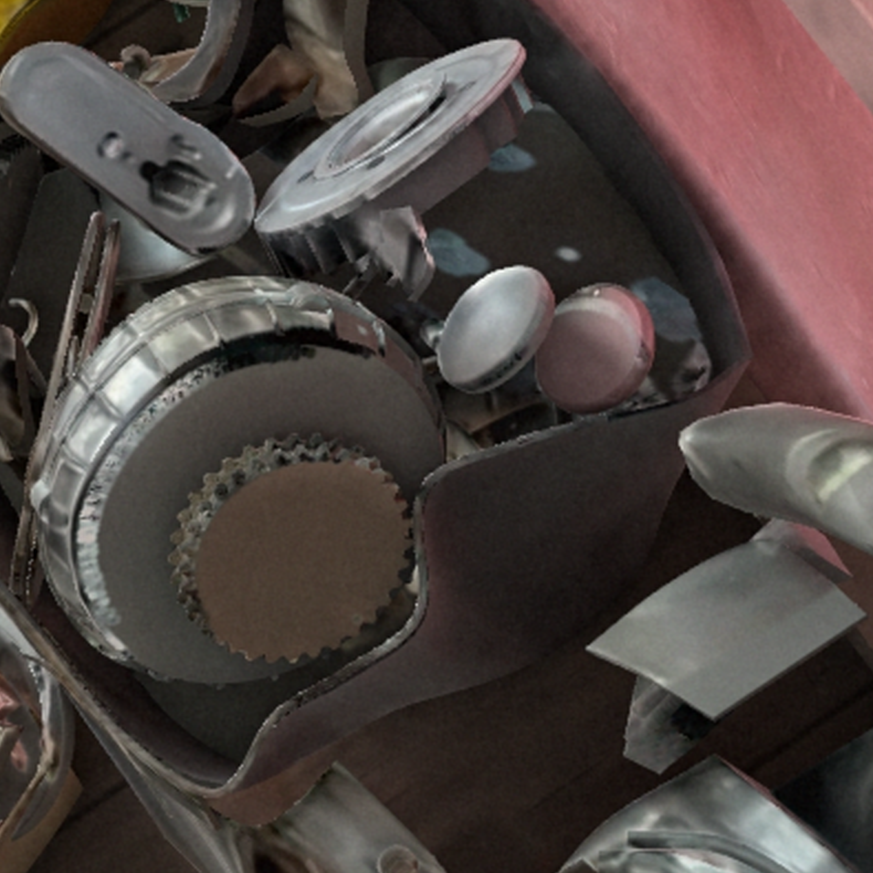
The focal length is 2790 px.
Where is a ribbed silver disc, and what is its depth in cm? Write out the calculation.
Pixel: (270, 427)
Opposite edges: (184, 680), (290, 278)
Apparent span = √((290 − 184)² + (680 − 278)²) = 416 px
Actual span ≈ 16.7 cm
Depth = focal length × actual span / apparent span = 2790 × 16.7 / 416 = 112.0 cm
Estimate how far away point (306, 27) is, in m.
1.20
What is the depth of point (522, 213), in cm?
120.7
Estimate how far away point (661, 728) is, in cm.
113.6
